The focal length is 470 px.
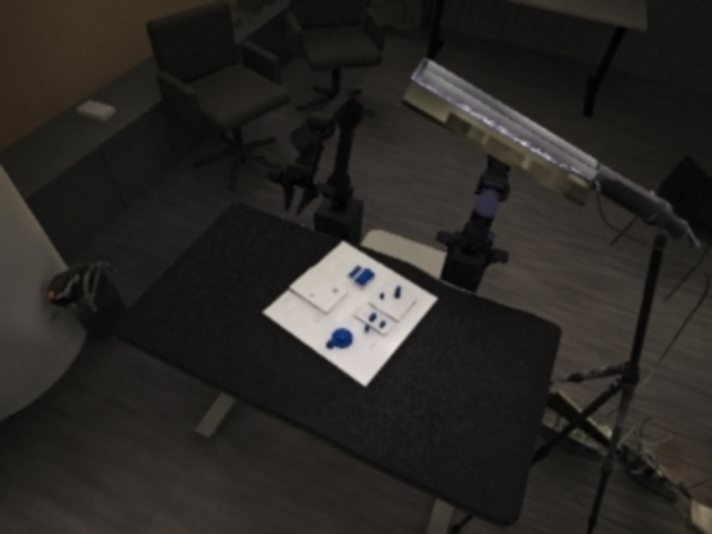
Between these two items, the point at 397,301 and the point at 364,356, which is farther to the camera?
the point at 397,301

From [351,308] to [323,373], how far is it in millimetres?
228

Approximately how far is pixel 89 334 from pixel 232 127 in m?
1.234

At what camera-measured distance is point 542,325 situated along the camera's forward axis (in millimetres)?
1424

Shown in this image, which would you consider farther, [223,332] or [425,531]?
[425,531]

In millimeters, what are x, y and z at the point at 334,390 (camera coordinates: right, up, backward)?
(-56, -332, -1257)

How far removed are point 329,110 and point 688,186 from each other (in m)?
1.854

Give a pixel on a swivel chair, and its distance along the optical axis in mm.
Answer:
[212,104], 2547 mm

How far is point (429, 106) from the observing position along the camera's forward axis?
76.0cm

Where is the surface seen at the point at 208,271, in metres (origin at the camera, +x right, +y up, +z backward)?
(-0.466, -0.015, -1.499)

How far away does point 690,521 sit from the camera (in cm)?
175.1

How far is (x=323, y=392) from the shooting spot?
1252 millimetres

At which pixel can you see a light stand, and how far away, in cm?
(527,134), 77.9 cm

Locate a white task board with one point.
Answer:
(305, 310)

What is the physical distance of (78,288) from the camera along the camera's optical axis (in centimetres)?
191.3

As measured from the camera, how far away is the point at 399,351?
52.85 inches

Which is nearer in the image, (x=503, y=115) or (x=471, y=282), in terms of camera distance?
(x=503, y=115)

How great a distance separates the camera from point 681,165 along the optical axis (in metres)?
2.183

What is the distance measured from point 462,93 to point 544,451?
111.4 centimetres

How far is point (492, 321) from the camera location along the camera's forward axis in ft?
4.672
